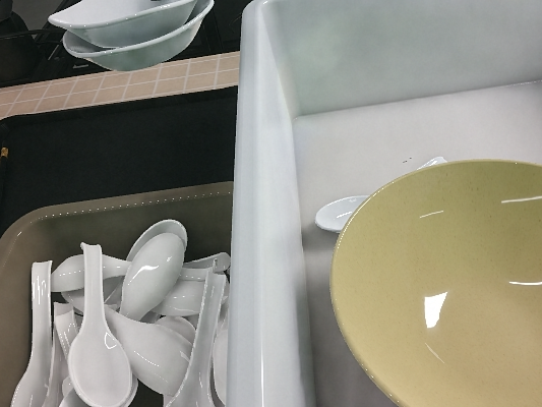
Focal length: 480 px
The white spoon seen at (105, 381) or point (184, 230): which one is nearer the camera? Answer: the white spoon seen at (105, 381)
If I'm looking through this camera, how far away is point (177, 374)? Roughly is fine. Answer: 12 inches
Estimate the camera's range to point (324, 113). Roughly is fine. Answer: 23 inches
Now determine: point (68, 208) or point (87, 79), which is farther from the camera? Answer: point (87, 79)
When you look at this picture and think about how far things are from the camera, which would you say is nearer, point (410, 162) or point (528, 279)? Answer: point (528, 279)
